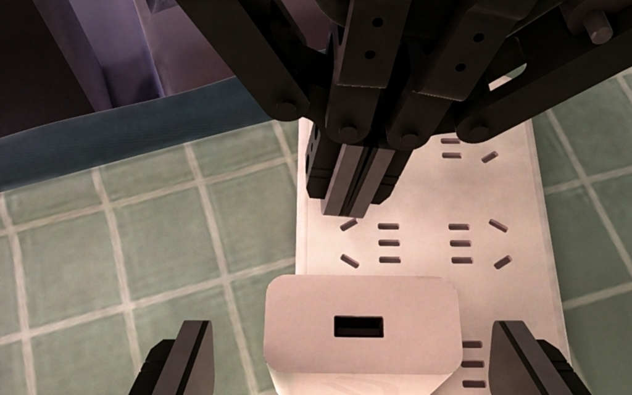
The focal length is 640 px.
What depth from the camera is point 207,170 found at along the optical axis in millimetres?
272

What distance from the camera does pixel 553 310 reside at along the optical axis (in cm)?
21.4

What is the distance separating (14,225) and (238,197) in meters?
0.092

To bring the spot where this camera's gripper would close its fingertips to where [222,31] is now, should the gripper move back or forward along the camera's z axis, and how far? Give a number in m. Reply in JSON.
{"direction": "back", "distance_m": 0.029}

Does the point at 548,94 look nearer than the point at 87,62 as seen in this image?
Yes

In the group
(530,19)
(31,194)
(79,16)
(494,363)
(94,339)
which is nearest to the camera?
(530,19)

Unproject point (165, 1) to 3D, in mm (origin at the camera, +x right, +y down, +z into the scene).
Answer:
(-113, -146, 474)

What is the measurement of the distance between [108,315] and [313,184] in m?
0.104

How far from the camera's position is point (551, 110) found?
285mm

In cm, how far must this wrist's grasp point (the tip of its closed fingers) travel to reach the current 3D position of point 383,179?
5.4

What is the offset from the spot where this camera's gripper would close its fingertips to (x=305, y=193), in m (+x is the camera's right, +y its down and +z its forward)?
(-0.013, -0.042, 0.059)

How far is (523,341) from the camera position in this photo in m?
0.155

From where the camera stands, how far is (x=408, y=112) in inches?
6.59

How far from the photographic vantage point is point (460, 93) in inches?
6.13

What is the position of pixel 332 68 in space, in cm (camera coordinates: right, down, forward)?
(0.5, -3.5, 17.4)

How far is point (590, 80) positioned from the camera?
160mm

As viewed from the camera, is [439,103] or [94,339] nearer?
[439,103]

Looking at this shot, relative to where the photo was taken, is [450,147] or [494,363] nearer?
[494,363]

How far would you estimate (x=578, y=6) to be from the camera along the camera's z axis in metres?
0.151

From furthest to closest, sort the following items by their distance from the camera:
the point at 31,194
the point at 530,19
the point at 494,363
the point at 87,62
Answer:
the point at 87,62 → the point at 31,194 → the point at 494,363 → the point at 530,19

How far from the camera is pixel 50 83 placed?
483 mm

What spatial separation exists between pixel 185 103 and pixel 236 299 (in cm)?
9.7

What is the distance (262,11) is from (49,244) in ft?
0.513

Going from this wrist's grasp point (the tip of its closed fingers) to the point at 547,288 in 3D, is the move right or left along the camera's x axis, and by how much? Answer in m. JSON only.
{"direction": "right", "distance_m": 0.070}

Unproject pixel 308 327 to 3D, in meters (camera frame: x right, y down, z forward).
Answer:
(-0.002, 0.033, 0.162)

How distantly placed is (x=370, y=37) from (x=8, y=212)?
7.48 inches

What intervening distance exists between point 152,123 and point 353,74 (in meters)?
0.157
